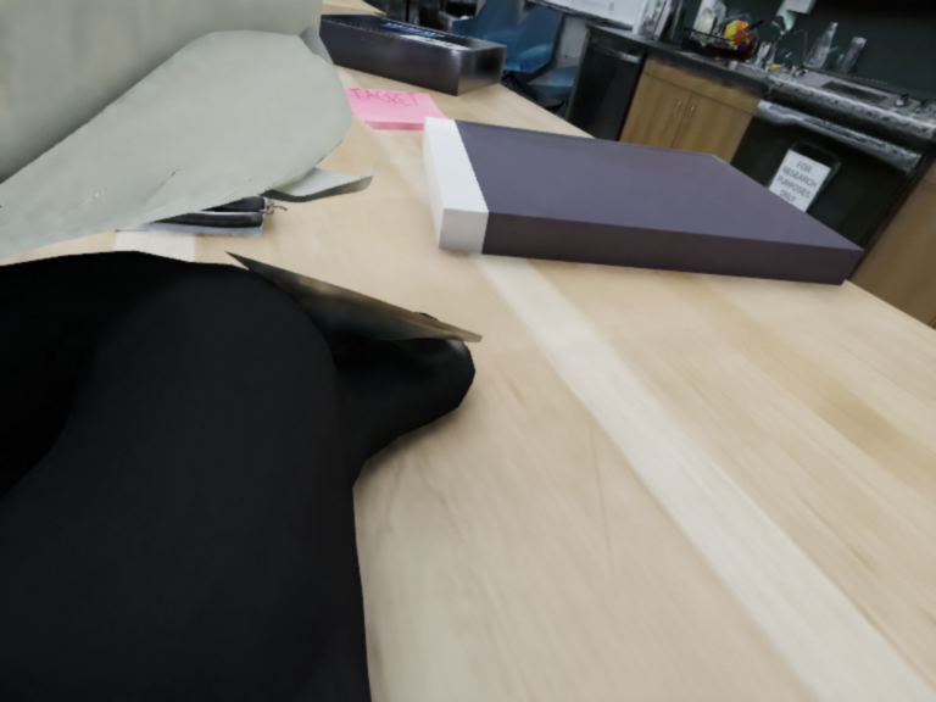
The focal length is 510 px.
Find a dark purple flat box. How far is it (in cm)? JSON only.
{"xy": [489, 207], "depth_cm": 21.7}
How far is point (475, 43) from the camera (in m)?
0.53
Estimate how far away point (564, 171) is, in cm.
27.6
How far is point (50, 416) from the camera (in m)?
0.09
